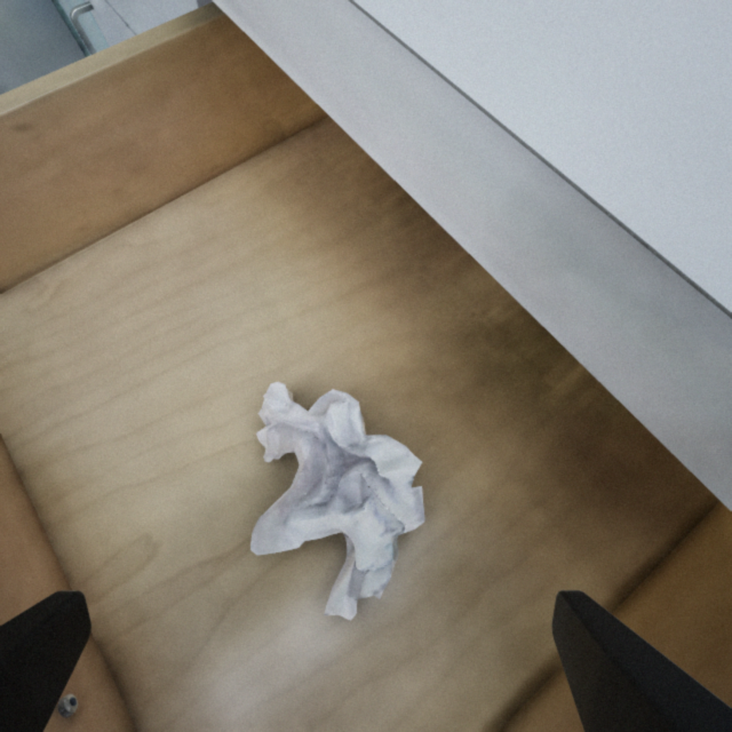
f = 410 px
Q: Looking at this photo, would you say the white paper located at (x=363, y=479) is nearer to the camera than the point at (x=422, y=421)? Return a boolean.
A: true
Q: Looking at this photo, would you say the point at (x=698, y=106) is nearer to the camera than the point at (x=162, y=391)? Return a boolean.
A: true
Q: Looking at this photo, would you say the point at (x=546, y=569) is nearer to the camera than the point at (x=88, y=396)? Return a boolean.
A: true
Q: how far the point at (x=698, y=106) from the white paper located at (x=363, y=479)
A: 0.149 meters
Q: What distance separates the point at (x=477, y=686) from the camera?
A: 0.178 meters
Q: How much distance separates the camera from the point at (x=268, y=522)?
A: 0.176 meters
